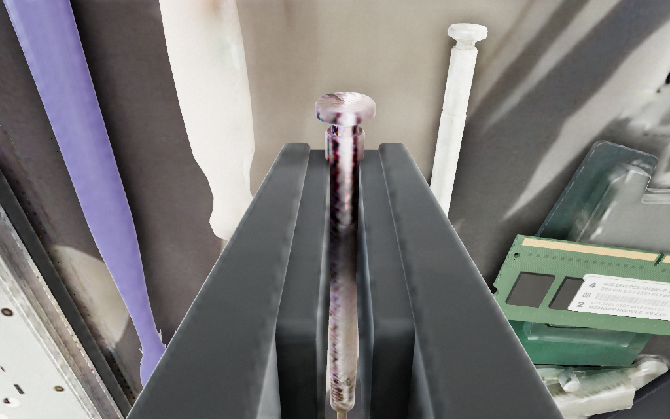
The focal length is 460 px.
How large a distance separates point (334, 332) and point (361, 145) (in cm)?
3.7

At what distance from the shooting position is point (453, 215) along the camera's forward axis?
12.7 cm

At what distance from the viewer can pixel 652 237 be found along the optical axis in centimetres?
12.6

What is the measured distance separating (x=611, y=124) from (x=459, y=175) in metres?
0.039

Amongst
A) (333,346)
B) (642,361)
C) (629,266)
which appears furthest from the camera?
(642,361)

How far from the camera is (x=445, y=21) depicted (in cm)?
9.9

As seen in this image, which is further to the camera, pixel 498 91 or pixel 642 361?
pixel 642 361

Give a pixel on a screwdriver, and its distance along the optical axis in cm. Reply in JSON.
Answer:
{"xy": [464, 45], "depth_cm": 9.6}

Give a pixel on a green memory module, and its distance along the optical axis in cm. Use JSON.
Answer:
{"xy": [558, 275], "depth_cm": 12.9}

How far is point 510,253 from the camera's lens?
0.407ft

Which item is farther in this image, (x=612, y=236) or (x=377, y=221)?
(x=612, y=236)

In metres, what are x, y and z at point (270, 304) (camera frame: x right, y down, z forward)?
(-0.005, 0.007, 0.035)

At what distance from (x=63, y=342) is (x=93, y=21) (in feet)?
0.282

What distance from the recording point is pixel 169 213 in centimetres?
12.3

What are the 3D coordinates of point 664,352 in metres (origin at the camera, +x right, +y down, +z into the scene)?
(0.118, 0.051, 0.164)

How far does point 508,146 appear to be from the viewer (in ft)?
0.382

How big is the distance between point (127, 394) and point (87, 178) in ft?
0.316

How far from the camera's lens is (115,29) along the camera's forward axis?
97mm

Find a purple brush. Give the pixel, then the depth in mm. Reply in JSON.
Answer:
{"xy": [48, 24], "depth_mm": 88}

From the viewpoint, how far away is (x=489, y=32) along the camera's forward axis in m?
0.101
